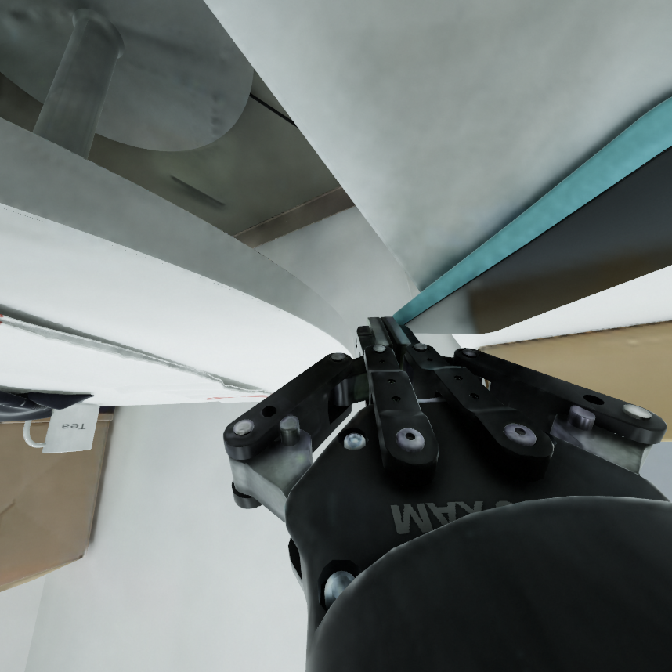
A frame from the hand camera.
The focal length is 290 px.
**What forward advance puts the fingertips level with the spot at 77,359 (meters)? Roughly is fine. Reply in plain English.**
Measured along the approach axis, the fingertips are short of the spot at 77,359 by 0.04 meters.

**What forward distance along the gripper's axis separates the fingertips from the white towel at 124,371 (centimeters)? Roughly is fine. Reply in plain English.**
The forward distance from the fingertips along the tool axis to the white towel at 124,371 is 9 centimeters.

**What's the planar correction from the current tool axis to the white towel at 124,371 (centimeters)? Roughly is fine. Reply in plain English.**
To center the white towel at 124,371 on the tool axis, the gripper moves 22 centimeters left and 8 centimeters down.

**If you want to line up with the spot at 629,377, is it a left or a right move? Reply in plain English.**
The side of the gripper that the spot at 629,377 is on is the right.

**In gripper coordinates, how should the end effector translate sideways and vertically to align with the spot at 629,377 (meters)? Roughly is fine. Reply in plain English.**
Aligning the claw with the spot at 629,377 in the gripper frame takes 0.19 meters right and 0.05 meters down.

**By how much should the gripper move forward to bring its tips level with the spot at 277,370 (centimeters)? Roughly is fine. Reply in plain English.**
The along-axis distance from the fingertips to the spot at 277,370 works out to 14 centimeters.

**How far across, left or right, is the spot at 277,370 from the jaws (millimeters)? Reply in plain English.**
With respect to the gripper tips, the lateral displacement of the spot at 277,370 is 82 millimeters left.

